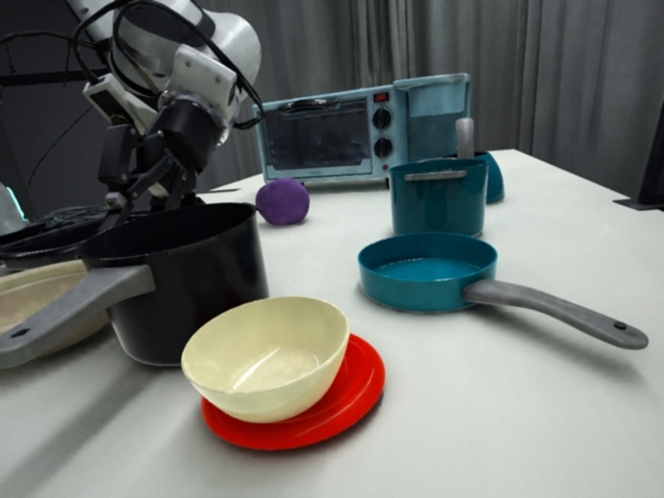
depth of the teal frying pan seen at (469, 273) = 32.4 centimetres
viewer distance to the pale yellow bowl seen at (272, 382) = 19.9 centimetres
depth at the black pot seen at (187, 278) = 21.2 centimetres
point (234, 434) or point (587, 76) farther away = point (587, 76)
farther of point (231, 360) and point (6, 298) = point (6, 298)
point (329, 299) z-depth = 31.0 centimetres
point (532, 494) to point (587, 76) dist = 149.9 centimetres
point-to-point distance point (6, 298)–the pale yellow bowl seen at (272, 382) = 29.0 centimetres
